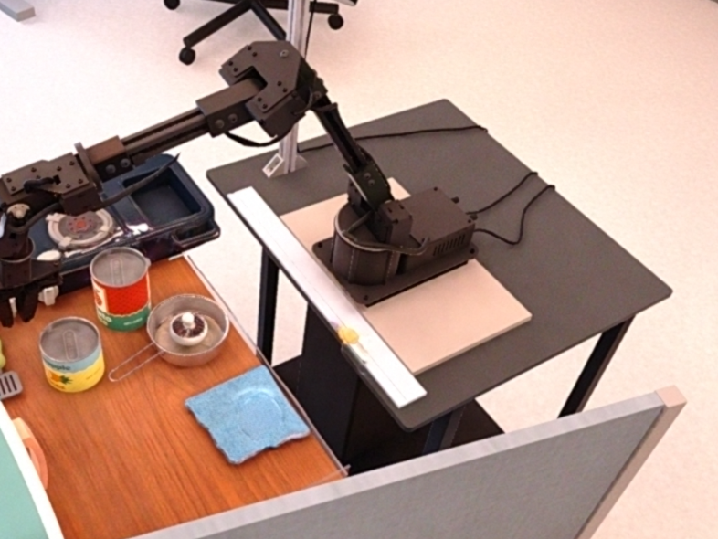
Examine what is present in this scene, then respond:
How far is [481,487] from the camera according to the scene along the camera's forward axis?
74.9 centimetres

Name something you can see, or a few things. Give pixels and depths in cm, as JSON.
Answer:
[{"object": "silver metal pot", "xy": [193, 303], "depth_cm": 102.0}, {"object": "tomato sauce can", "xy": [127, 281], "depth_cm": 95.5}, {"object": "blue folded cloth", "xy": [258, 412], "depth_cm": 92.6}]

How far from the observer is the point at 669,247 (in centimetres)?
237.8

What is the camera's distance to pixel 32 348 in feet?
3.150

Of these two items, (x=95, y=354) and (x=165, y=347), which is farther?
(x=165, y=347)

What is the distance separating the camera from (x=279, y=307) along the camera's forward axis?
2.023 meters

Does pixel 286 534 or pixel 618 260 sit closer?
pixel 286 534

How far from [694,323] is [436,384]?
1399 millimetres

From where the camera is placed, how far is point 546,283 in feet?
3.809

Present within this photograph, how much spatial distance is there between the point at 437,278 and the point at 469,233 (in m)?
0.075

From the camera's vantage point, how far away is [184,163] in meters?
2.373

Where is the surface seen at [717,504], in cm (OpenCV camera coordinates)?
(77.5, 50.9, 178.0)

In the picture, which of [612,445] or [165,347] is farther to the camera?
[165,347]

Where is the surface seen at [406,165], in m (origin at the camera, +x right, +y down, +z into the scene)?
(0.076, -0.164, 1.313)

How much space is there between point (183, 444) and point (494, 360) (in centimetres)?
40.4

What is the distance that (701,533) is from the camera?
1725mm

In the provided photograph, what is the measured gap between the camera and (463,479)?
72.1cm

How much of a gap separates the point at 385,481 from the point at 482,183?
0.726m
